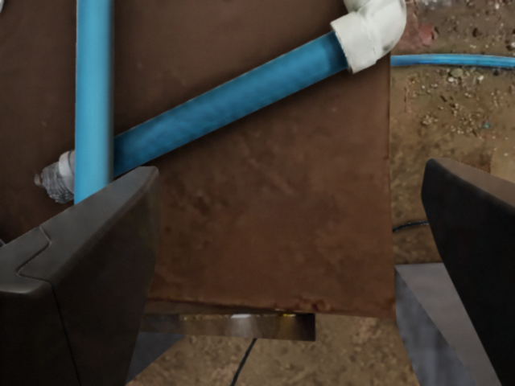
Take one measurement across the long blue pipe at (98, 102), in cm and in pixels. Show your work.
Physical span ≈ 2.0 cm
Endpoints: (75, 102), (113, 102)
Span in the image = 113 - 75 = 38 px
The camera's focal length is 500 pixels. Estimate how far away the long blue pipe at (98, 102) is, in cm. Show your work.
Distance from the camera = focal length · physical span / span in the image = 500 · 2.0 / 38 = 26.3 cm
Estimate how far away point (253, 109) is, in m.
0.28
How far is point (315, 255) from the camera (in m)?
0.29
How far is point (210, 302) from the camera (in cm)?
30.2
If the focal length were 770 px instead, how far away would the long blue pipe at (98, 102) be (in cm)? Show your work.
Distance from the camera = focal length · physical span / span in the image = 770 · 2.0 / 38 = 40.5 cm
